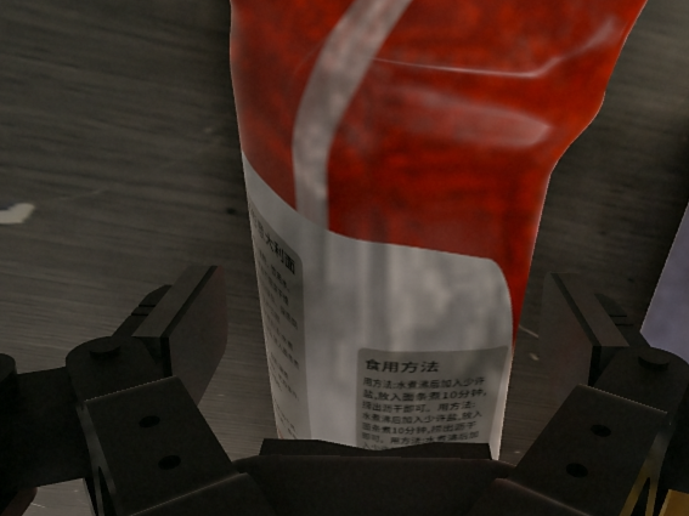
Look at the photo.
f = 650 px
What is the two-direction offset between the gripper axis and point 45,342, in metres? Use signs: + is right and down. [-0.100, +0.028]
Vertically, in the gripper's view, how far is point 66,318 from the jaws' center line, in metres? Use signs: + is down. +0.017
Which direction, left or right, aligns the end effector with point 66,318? left
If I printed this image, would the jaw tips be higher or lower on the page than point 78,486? higher
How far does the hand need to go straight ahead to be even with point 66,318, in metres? 0.026
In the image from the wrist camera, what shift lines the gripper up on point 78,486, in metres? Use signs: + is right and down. [-0.121, +0.112]
